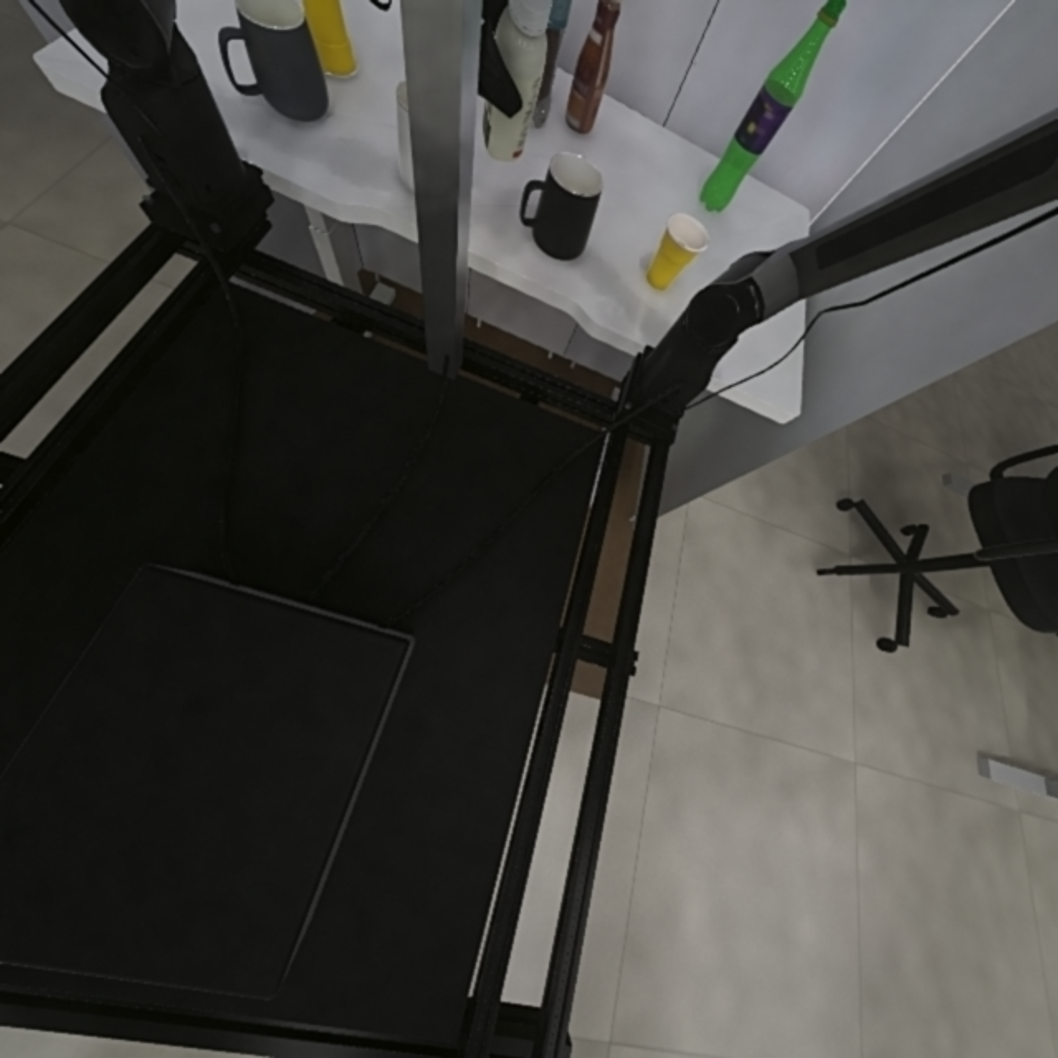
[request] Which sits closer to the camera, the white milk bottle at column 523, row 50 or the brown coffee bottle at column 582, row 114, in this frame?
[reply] the white milk bottle
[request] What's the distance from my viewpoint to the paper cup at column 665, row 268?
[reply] 21.8 inches
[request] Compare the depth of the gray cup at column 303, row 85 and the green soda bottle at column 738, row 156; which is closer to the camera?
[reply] the gray cup
